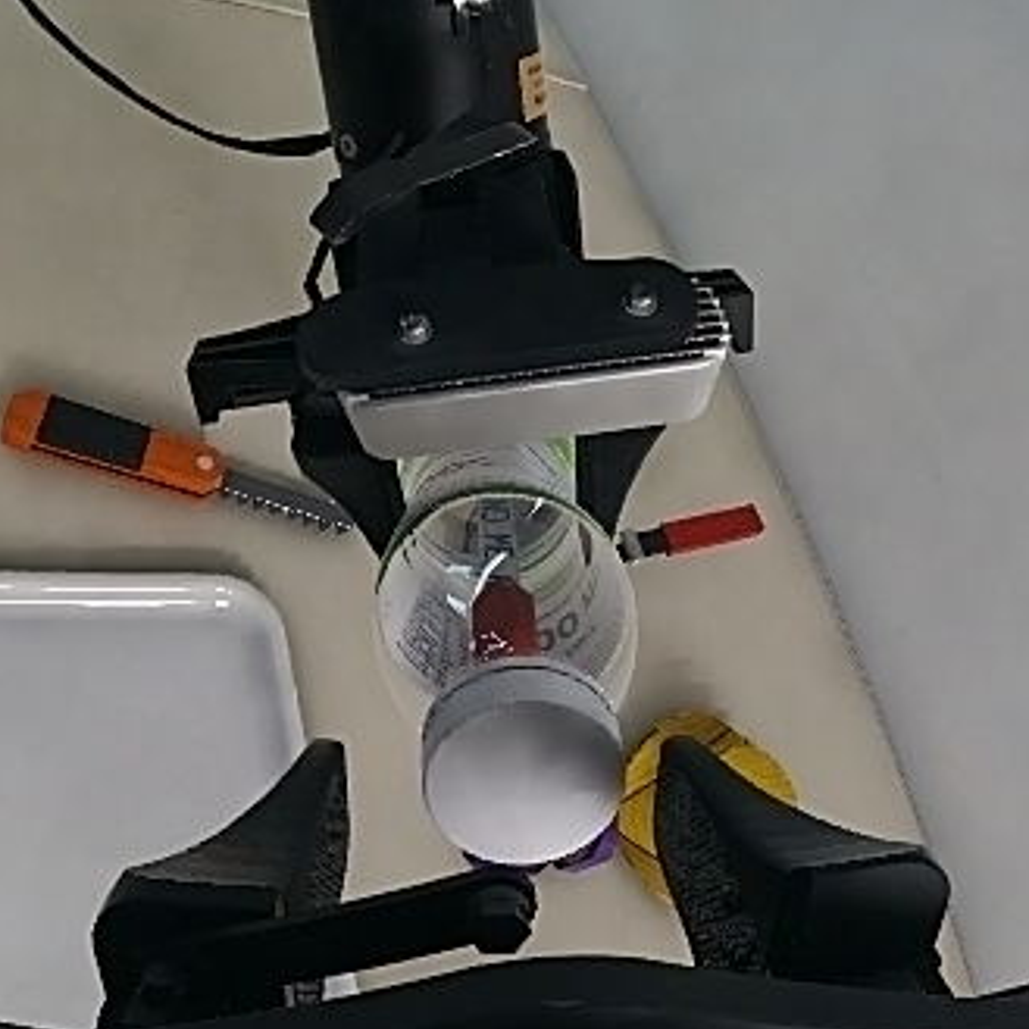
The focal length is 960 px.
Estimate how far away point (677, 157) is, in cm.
81.3
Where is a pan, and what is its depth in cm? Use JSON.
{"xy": [736, 530], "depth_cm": 56.0}
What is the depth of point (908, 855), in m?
0.103
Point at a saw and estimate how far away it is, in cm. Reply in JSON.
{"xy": [111, 458], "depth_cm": 44.2}
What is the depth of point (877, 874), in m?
0.102
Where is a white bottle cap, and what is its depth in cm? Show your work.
Pixel: (533, 727)
Edge pixels: (422, 766), (625, 766)
Size in the image = 625 - 422 = 203 px
Actual size ~ 3.8 cm
Distance from the camera = focal length * actual size / size in the image = 960 * 3.8 / 203 = 18.0 cm
